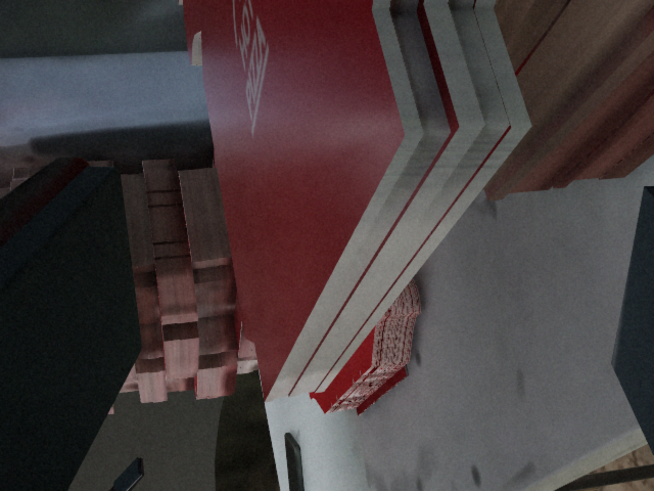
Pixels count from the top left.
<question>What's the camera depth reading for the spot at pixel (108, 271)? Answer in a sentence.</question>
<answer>From the viewpoint of this photo, the spot at pixel (108, 271) is 7.4 cm away.</answer>
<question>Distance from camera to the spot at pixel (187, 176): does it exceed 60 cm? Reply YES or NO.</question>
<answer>YES</answer>
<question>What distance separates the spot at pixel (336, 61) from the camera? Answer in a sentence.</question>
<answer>The spot at pixel (336, 61) appears at a camera distance of 11.2 cm.</answer>
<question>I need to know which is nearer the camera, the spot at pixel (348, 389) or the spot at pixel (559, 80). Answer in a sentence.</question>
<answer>Of the spot at pixel (348, 389) and the spot at pixel (559, 80), nearest the camera position is the spot at pixel (559, 80).</answer>
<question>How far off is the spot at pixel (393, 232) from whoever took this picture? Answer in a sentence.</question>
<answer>The camera is separated from the spot at pixel (393, 232) by 11.8 cm.</answer>
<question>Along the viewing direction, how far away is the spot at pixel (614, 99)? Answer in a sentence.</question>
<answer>The spot at pixel (614, 99) has a depth from the camera of 22.0 cm.</answer>
